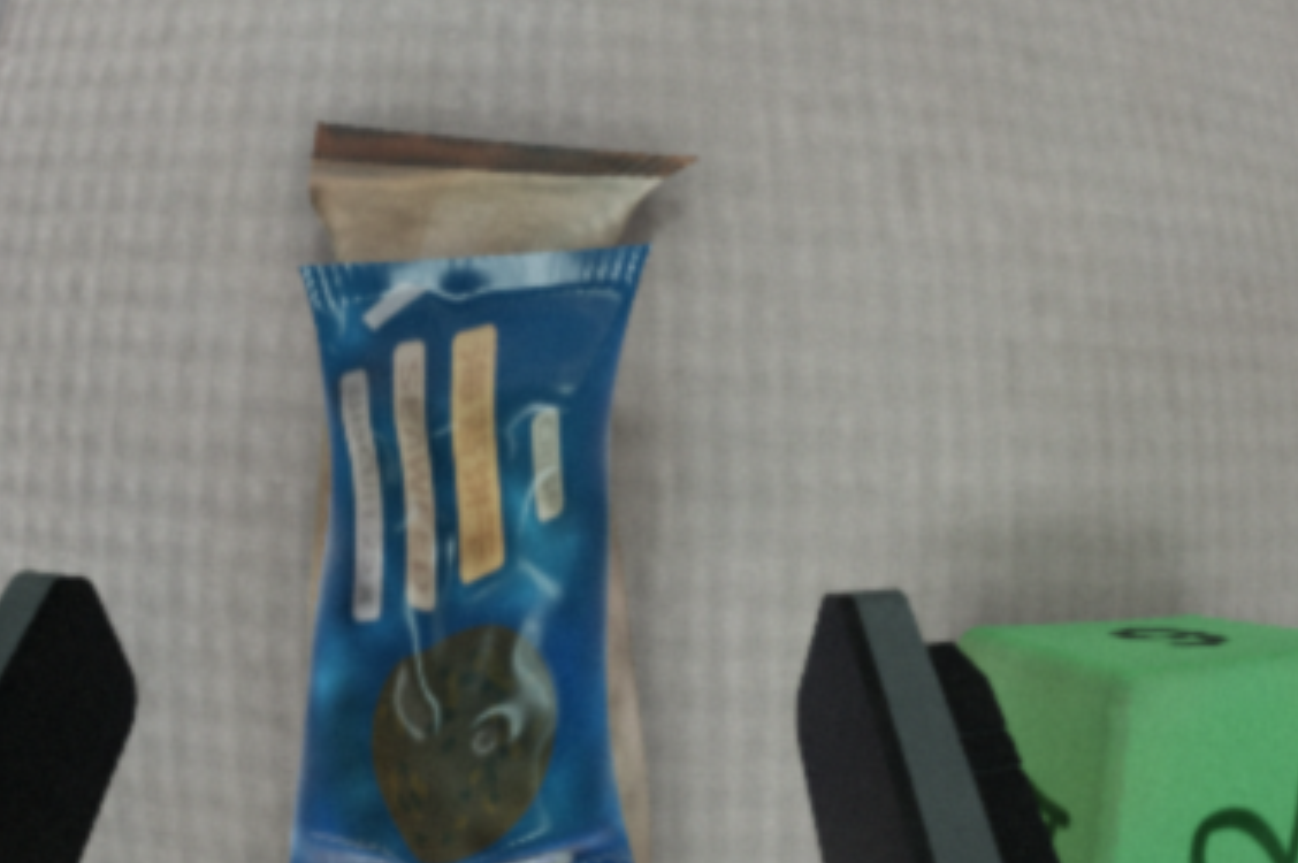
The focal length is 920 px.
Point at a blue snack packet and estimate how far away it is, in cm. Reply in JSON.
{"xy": [491, 761], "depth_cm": 12.4}
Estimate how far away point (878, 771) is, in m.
0.063
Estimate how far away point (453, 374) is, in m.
0.143
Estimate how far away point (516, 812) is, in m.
0.121
